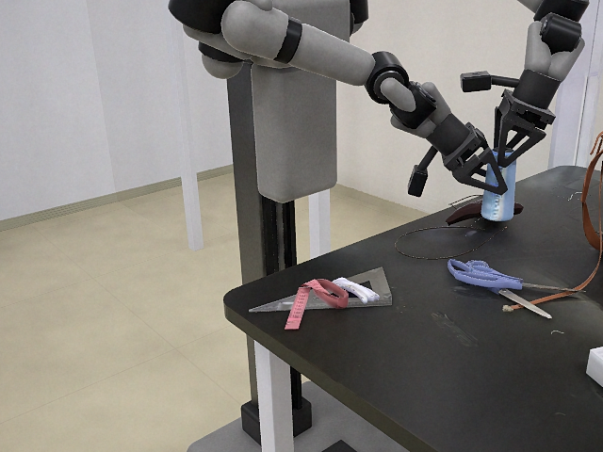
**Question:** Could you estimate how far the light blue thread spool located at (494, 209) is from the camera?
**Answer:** 98 centimeters

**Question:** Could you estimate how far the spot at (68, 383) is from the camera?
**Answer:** 228 centimeters

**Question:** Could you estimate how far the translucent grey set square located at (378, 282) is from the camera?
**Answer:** 96 centimeters

